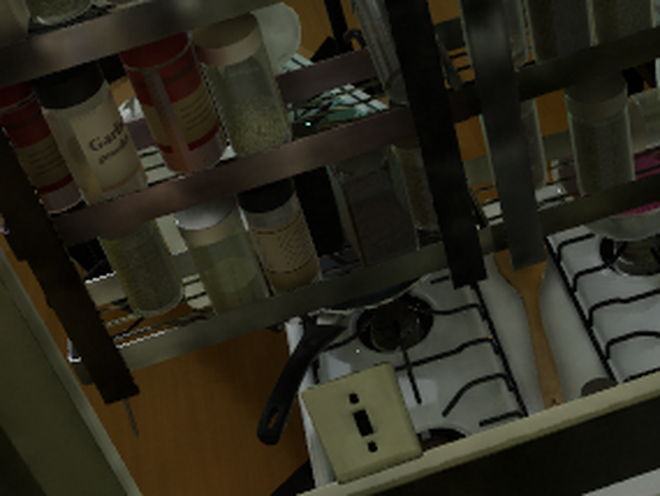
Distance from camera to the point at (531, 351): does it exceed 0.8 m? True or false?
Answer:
true
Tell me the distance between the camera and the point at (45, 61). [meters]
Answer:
0.66
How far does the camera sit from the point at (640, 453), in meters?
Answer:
1.00
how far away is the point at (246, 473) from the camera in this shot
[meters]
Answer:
2.54
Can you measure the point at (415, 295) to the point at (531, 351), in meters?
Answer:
0.20
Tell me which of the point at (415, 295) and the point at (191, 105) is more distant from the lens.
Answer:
point at (415, 295)
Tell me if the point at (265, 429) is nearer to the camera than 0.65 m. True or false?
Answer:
false
